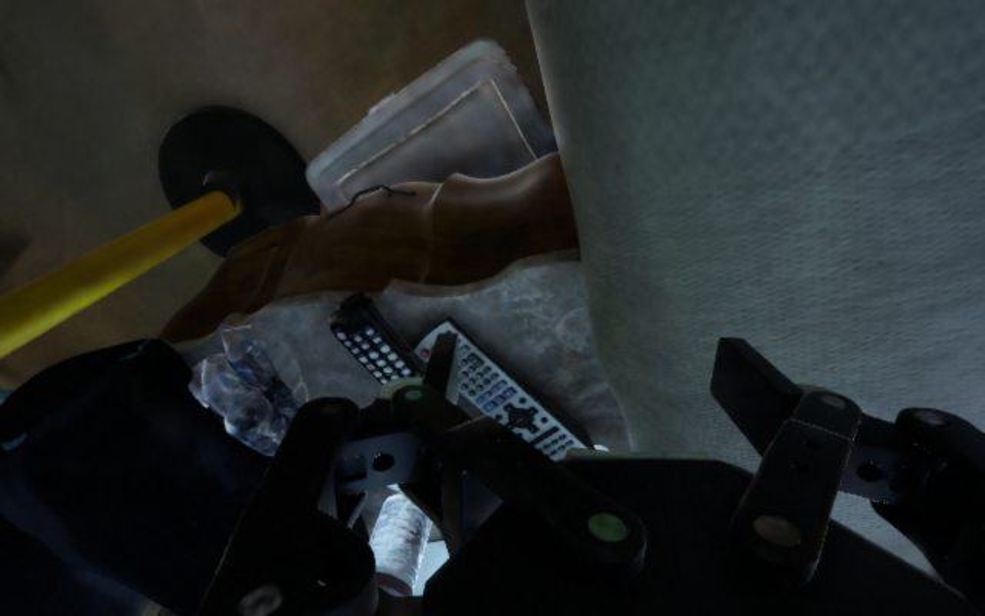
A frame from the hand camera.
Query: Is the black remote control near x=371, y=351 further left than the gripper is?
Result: yes
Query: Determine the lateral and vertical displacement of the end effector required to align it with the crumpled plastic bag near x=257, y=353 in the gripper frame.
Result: 24.3 cm to the left, then 10.8 cm down
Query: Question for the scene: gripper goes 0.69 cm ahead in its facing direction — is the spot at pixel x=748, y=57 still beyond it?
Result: yes
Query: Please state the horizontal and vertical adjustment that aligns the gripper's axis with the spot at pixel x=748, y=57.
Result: 5.1 cm to the right, then 9.7 cm up
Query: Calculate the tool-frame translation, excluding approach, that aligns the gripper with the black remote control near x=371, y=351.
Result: 14.1 cm to the left, then 10.4 cm down
